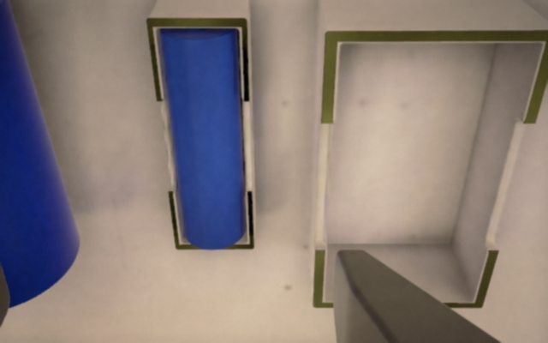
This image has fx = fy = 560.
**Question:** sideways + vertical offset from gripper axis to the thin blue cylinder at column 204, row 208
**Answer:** In gripper coordinates, pointing the fingers straight at the thin blue cylinder at column 204, row 208 calls for a shift of 1 mm to the right and 12 mm down.

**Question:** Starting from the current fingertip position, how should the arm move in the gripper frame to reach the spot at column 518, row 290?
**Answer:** 83 mm to the right, 50 mm down and 53 mm forward, relative to the hand.

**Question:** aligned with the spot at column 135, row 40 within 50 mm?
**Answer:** yes

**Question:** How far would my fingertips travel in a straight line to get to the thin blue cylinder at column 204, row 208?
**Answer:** Around 37 mm to the thin blue cylinder at column 204, row 208.

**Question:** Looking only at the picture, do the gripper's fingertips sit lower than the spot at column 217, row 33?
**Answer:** Yes.

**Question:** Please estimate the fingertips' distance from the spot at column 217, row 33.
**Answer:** I estimate 45 mm.

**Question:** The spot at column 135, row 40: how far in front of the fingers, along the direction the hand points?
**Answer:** 48 mm ahead.

